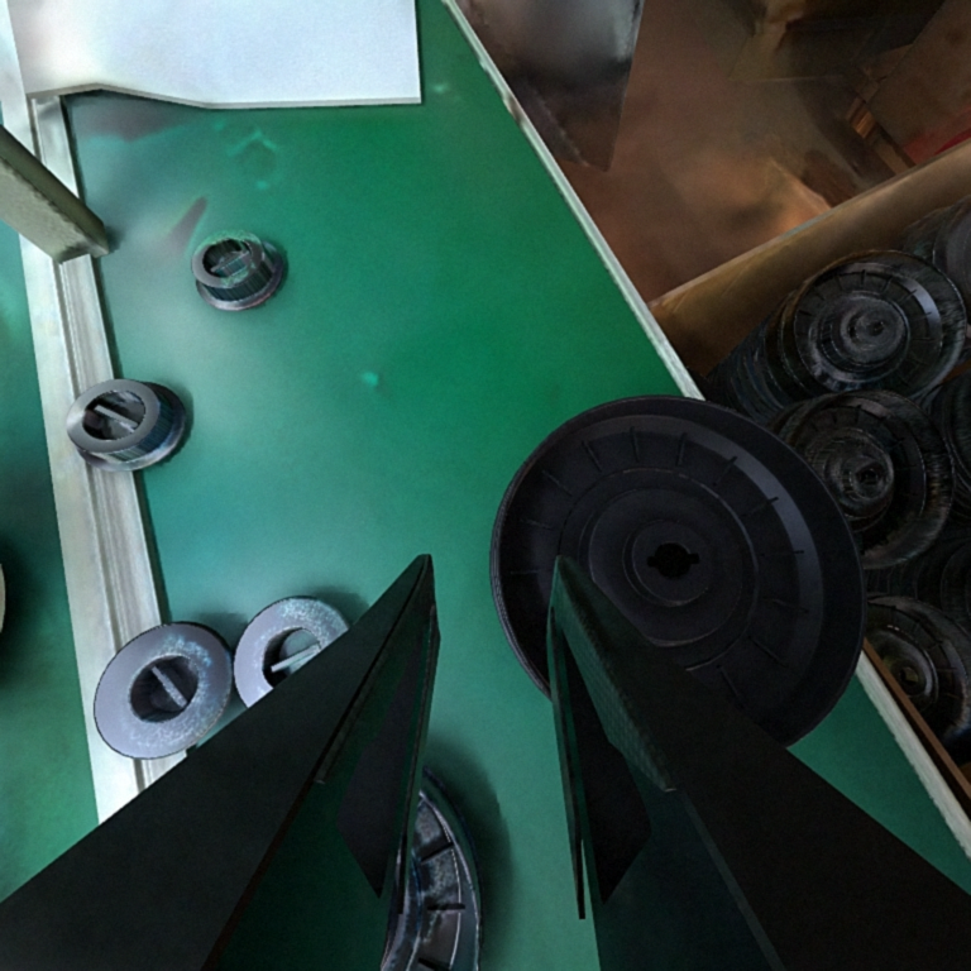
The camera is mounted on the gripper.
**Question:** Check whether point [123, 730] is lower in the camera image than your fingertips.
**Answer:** Yes.

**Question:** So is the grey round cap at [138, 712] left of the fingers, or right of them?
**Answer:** Hmm, left.

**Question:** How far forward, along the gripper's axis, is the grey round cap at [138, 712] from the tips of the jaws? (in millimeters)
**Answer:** 20 mm in the pointing direction.

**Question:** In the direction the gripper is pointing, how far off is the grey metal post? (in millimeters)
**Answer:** 212 mm more.

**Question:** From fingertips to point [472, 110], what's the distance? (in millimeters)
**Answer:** About 376 mm straight-line.

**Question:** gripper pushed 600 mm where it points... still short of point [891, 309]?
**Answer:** no

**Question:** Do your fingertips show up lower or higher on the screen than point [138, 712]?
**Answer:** In the picture, the fingertips appear higher than point [138, 712].

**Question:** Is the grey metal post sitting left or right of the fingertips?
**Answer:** I'd say left.

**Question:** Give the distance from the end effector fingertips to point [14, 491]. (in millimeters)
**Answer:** I'd put it at 317 mm.

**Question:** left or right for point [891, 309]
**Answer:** Right.

